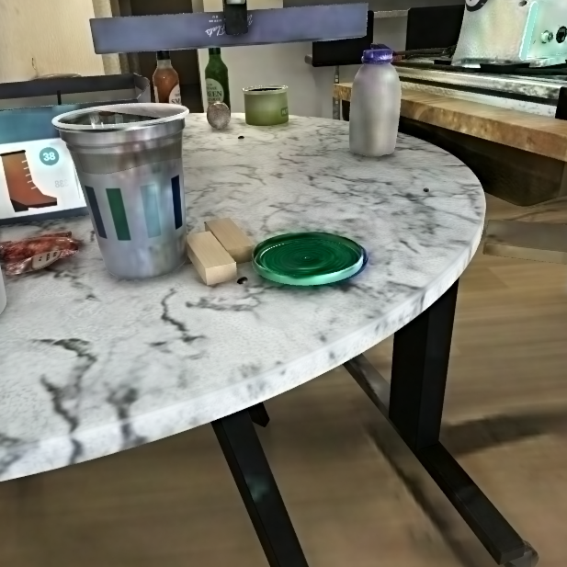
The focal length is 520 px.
Prompt: Of the point at [543, 455] and the white bottle at [378, 98], which has the smaller depth?
(a) the white bottle at [378, 98]
(b) the point at [543, 455]
Response: a

Prompt: Of the green lid at [324, 266] and the point at [356, 366], which has the smaller depth?
(a) the green lid at [324, 266]
(b) the point at [356, 366]
Response: a

Prompt: Of the small jar at [219, 119] and the tumbler at [129, 208], which has the smaller depth?
(a) the small jar
(b) the tumbler
Response: b

Prompt: Of the wooden block at [210, 266] and the open green container at [273, 97], which has the smaller depth?
(a) the wooden block
(b) the open green container
Response: a

